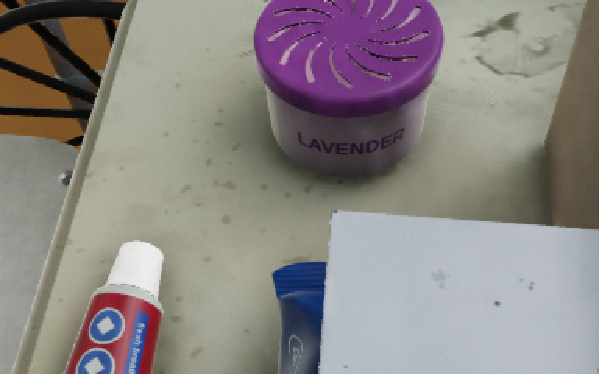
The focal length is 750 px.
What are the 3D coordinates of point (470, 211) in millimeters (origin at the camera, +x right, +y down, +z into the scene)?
(57, 8, 260)

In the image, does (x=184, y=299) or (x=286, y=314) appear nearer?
(x=286, y=314)

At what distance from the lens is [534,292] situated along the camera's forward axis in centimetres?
14.6

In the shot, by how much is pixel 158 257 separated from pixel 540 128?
0.145m

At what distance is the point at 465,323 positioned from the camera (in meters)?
0.143

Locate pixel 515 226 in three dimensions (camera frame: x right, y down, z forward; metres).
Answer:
(0.042, 0.008, 0.154)

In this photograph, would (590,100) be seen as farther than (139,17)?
No

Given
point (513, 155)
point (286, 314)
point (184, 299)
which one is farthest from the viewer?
point (513, 155)

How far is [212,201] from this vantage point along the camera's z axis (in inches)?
10.50

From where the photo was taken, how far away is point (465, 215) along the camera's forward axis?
259 mm

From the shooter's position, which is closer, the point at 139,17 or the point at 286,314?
the point at 286,314

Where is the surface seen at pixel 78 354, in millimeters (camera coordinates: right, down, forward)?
(-63, 48, 214)

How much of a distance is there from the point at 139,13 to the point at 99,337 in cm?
16.5

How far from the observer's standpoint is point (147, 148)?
0.282 meters

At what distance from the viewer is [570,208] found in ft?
0.764

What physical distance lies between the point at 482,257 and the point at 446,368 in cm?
2.4

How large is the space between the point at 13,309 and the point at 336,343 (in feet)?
1.035

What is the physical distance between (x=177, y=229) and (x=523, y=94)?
0.455 ft

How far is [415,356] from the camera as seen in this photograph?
13.9cm

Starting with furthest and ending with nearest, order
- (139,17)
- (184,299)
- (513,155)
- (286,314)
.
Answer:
(139,17) → (513,155) → (184,299) → (286,314)

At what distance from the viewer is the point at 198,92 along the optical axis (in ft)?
0.976

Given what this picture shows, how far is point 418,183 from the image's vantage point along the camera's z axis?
0.879 feet

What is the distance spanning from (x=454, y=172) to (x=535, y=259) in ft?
0.400
